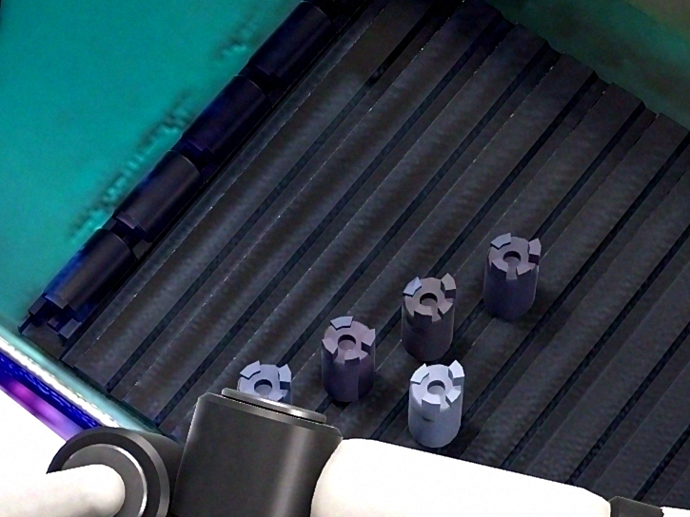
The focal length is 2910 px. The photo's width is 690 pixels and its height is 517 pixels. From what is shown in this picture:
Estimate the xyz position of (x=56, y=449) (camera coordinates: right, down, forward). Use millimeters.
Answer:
(-159, 105, 1603)

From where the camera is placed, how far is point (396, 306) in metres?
1.65

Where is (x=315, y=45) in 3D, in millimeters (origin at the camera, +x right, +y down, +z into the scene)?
(-17, -126, 1710)

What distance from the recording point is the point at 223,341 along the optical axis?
1642 mm

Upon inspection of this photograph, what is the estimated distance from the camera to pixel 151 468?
122.7cm

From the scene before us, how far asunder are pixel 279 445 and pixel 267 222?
480 millimetres

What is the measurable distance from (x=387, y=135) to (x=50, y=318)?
0.22 metres

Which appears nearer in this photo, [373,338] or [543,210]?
[373,338]

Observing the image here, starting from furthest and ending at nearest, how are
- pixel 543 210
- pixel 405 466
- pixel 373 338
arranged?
1. pixel 543 210
2. pixel 373 338
3. pixel 405 466

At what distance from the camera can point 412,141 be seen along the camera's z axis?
1703mm

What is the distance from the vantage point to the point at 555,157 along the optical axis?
1693mm

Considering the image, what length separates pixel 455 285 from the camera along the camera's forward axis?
1585mm

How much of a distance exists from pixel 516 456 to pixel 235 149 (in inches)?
9.95

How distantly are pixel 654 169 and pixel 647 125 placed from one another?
0.106 feet

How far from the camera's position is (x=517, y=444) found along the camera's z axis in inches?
63.48

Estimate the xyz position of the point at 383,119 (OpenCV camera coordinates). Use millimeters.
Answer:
(22, -82, 1704)

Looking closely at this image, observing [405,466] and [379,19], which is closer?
[405,466]

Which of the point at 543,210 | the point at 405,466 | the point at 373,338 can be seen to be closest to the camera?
the point at 405,466

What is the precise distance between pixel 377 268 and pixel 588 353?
131mm

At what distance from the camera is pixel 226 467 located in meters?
1.21

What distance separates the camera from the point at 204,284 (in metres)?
1.66

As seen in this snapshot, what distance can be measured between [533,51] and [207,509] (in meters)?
0.59

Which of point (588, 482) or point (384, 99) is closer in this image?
point (588, 482)
